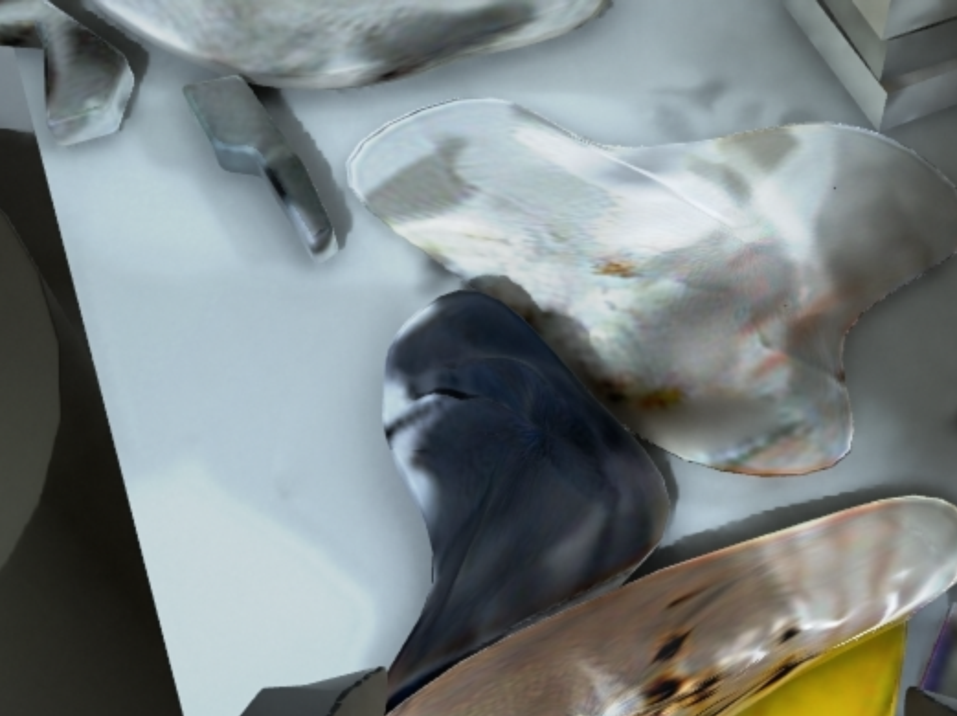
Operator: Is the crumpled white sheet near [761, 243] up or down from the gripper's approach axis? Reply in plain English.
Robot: In the gripper's own frame, the vertical direction toward the crumpled white sheet near [761, 243] is up.
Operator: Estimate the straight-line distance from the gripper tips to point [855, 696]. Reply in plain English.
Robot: About 138 mm.
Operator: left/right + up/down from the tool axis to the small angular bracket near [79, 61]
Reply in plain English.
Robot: That's 192 mm left and 140 mm up.
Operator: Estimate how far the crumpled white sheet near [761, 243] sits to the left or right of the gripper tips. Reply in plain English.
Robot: For the crumpled white sheet near [761, 243]: 40 mm right.
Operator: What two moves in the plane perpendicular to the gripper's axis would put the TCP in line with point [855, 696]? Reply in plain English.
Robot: Aligning the claw with point [855, 696] in the gripper's own frame takes 58 mm right and 40 mm down.
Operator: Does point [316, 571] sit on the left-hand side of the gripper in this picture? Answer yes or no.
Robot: Yes.
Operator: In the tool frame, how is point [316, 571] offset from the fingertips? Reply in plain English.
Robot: Using the gripper's own axes, the move from the fingertips to point [316, 571] is 89 mm left, 16 mm down and 147 mm forward.
